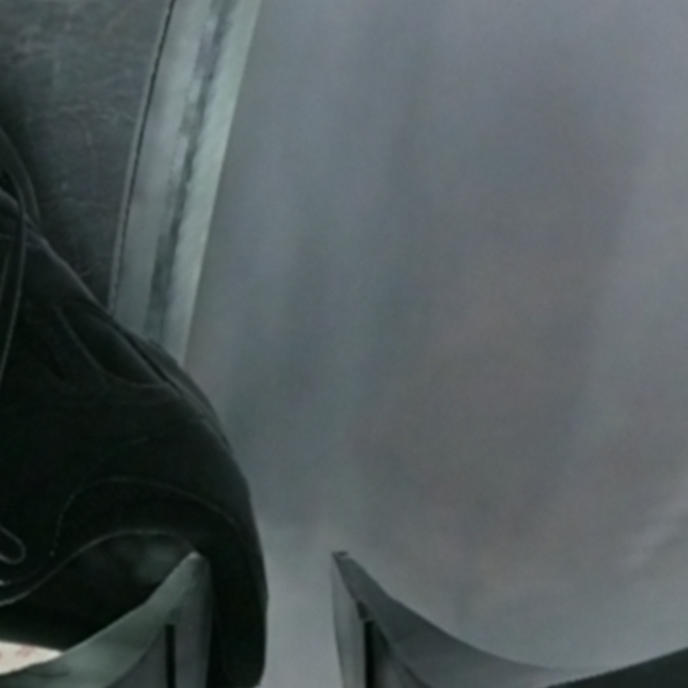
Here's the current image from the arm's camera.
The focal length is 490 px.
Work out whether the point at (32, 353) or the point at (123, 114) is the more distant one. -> the point at (123, 114)
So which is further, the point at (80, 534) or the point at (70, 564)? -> the point at (70, 564)
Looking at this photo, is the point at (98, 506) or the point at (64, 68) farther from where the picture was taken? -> the point at (64, 68)
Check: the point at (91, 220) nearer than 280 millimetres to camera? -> yes
